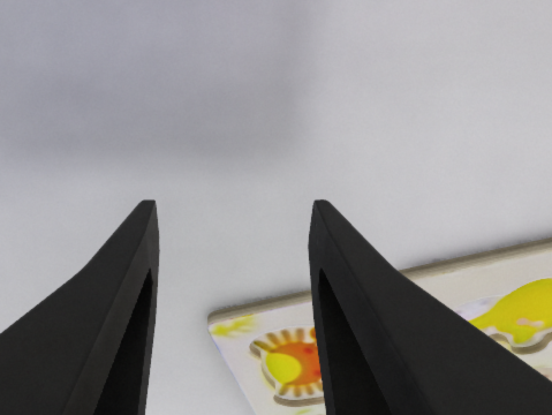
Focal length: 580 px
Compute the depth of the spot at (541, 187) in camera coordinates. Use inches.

Close to 7.9 in.

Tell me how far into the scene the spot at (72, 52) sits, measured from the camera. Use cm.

Close to 15.5 cm.

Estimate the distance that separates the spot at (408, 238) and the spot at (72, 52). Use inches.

The distance is about 5.1 in.

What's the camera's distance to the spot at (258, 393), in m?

Depth: 0.264 m.

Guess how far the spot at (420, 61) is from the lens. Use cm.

16.6 cm, roughly.

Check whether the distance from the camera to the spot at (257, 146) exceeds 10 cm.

yes

